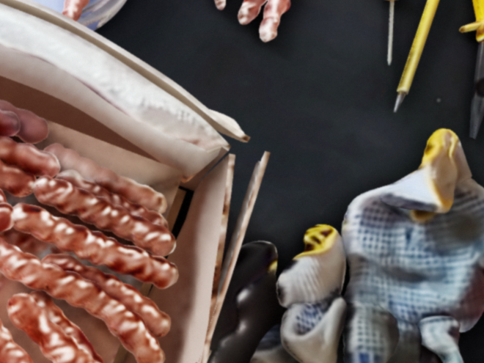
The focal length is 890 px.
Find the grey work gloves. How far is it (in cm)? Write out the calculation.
Pixel: (452, 267)
Edges: (304, 244), (475, 324)
Apparent size = √((475 − 304)² + (324 − 244)²) = 189 px
Real size ≈ 13.6 cm
Distance = focal length × real size ÷ apparent size = 890 × 13.6 ÷ 189 = 64.0 cm
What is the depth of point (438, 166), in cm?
64.6
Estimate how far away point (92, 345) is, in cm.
53.8
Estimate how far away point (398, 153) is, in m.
0.679
